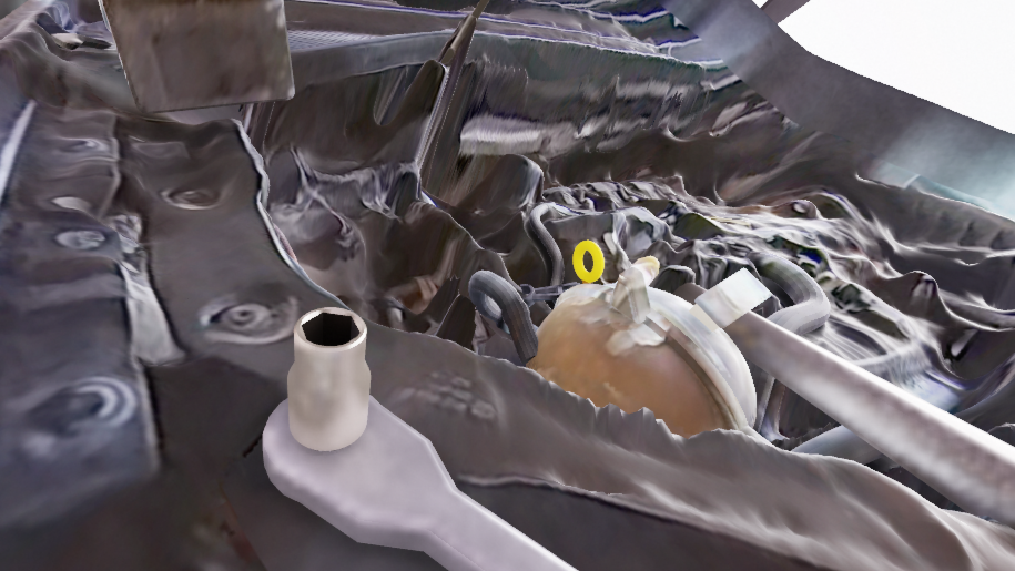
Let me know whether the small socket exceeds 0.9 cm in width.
yes
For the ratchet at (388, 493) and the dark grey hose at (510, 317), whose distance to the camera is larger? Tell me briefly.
The dark grey hose is further away.
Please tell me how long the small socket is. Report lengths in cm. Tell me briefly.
close to 3.9 cm
